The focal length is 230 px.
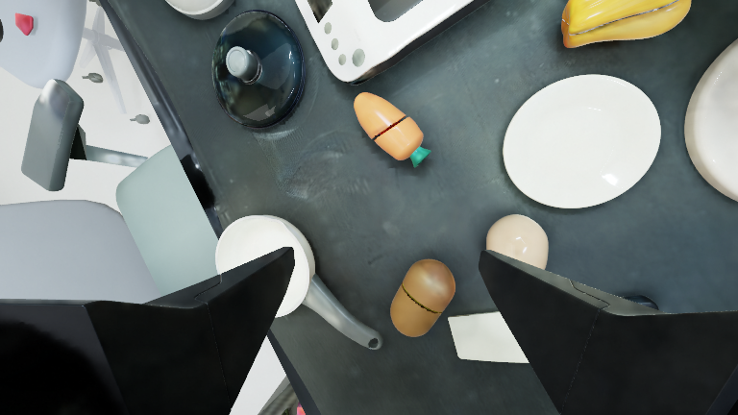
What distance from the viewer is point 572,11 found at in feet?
0.508

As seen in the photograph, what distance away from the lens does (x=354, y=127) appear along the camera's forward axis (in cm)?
23.3

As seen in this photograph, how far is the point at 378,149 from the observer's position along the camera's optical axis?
0.229 metres

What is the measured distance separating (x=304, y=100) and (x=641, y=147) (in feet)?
0.931

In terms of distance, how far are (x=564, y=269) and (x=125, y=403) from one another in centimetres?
26.6

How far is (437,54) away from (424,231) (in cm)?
16.0

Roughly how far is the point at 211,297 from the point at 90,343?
2.4cm

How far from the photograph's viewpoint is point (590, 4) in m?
0.148

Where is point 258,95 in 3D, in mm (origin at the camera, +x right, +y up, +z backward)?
(-113, 115, -239)

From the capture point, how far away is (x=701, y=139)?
0.159 meters

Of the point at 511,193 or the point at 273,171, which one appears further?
the point at 273,171

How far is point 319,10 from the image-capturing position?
198 millimetres

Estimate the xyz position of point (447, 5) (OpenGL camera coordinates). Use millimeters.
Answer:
(56, 145, -167)

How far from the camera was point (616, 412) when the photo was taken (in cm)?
5.4

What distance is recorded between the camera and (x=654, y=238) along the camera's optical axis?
18.1cm

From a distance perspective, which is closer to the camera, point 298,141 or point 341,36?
point 341,36
